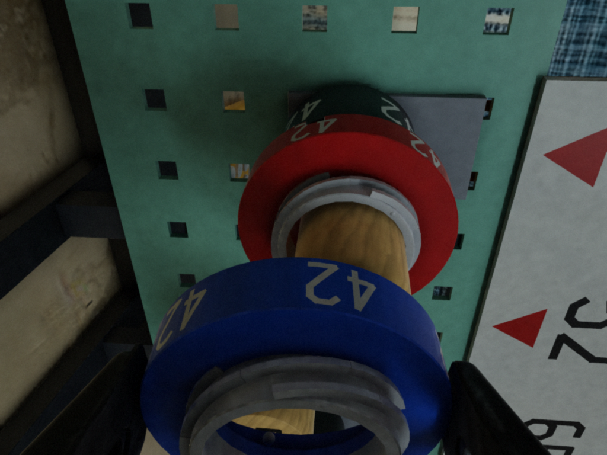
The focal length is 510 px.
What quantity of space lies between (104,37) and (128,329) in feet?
0.548

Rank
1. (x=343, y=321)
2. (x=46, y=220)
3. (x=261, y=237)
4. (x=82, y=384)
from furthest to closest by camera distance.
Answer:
(x=82, y=384)
(x=46, y=220)
(x=261, y=237)
(x=343, y=321)

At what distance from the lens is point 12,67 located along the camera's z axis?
212mm

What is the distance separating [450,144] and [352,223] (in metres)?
0.081

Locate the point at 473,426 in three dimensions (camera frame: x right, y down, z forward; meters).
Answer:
(0.029, 0.034, 0.087)

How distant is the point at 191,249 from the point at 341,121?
12.0 centimetres

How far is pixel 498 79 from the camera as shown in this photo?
0.587 ft

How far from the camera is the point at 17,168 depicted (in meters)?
0.223

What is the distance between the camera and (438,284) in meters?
0.235

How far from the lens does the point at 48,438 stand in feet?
0.250

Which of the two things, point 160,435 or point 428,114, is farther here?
point 428,114

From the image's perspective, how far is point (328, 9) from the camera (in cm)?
17.0

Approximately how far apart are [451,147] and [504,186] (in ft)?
0.098

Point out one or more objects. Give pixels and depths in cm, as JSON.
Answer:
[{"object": "adapter", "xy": [430, 215], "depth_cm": 14.5}, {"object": "step ring", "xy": [238, 317], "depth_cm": 8.3}]

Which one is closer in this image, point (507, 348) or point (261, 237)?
point (261, 237)

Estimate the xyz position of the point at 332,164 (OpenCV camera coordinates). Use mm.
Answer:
(8, -17, 138)

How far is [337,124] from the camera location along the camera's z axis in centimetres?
13.6

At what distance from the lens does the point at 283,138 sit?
0.142 metres
